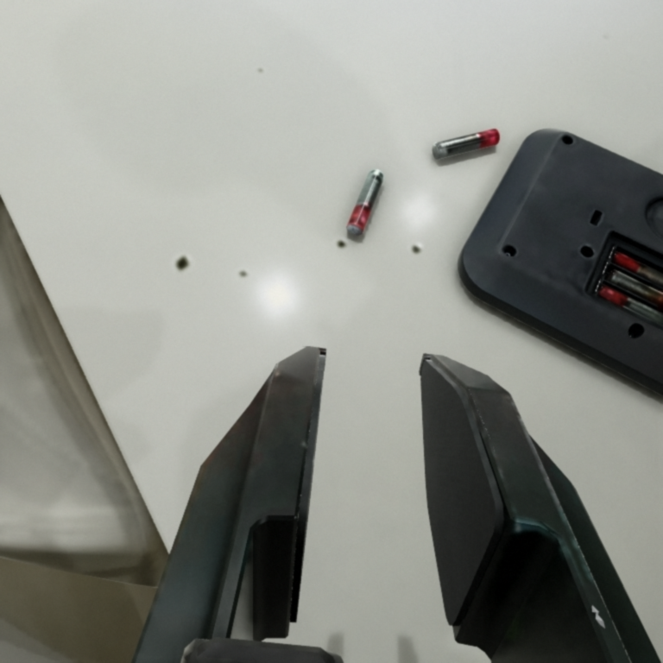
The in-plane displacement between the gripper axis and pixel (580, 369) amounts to 11 cm right and 9 cm down.
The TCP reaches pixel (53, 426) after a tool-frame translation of 15 cm left, 10 cm down and 7 cm forward.
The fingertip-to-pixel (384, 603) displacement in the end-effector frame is 1 cm right, 14 cm down and 2 cm forward.
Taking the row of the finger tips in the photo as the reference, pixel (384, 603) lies below it.
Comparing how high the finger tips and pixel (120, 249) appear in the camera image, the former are lower.
